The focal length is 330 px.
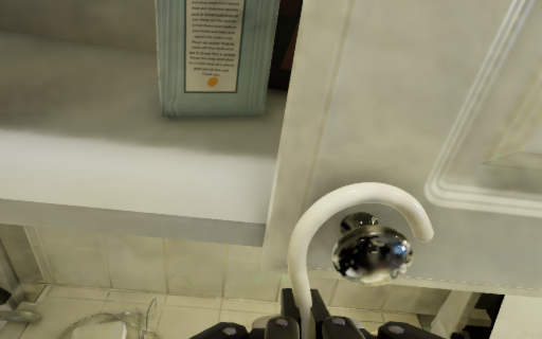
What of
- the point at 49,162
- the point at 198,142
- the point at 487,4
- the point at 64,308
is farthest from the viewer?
the point at 64,308

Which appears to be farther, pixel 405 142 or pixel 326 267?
pixel 326 267

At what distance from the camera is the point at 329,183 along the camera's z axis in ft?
0.440

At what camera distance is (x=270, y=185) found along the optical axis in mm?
205

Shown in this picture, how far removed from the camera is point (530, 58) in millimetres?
110

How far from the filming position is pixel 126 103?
0.273 meters

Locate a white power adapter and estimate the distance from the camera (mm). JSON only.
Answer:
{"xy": [83, 332], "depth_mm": 540}

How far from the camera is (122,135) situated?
0.231 m

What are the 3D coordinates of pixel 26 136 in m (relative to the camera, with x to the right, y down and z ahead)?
(-0.160, -0.022, 0.214)

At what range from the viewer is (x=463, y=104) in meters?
0.115

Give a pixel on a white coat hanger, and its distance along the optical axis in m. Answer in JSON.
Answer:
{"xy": [326, 201], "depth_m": 0.112}

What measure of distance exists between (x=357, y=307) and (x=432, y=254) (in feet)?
1.942

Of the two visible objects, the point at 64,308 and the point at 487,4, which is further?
the point at 64,308

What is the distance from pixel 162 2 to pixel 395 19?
16.9cm

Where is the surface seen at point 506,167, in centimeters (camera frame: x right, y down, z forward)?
(9.7, -0.1, 13.4)

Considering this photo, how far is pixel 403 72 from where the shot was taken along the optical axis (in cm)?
10.9

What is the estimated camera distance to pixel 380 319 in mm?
674

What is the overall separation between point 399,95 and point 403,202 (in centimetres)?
3.7

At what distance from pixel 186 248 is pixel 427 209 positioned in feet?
1.686
